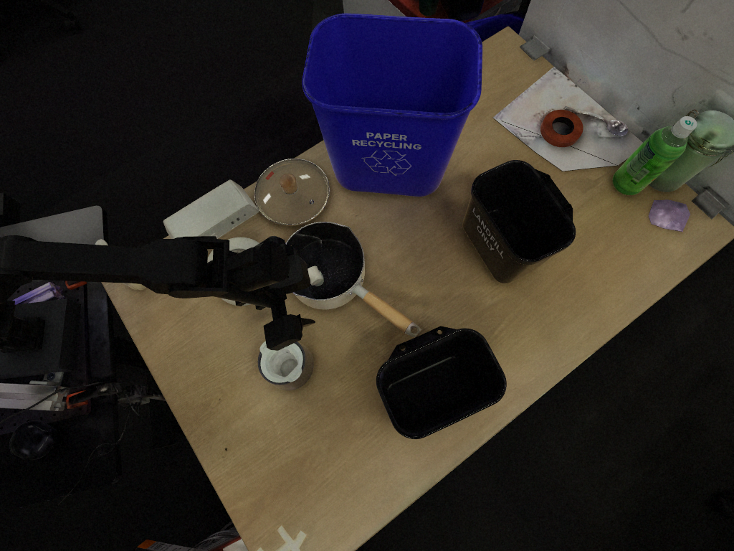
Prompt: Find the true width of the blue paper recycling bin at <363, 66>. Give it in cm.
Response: About 26 centimeters

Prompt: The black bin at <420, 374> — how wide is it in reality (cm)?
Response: About 19 centimeters

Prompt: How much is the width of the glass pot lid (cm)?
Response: About 17 centimeters

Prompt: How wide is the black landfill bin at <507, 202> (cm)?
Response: About 20 centimeters

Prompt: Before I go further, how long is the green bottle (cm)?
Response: About 20 centimeters

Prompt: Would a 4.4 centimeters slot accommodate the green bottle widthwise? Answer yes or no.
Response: No

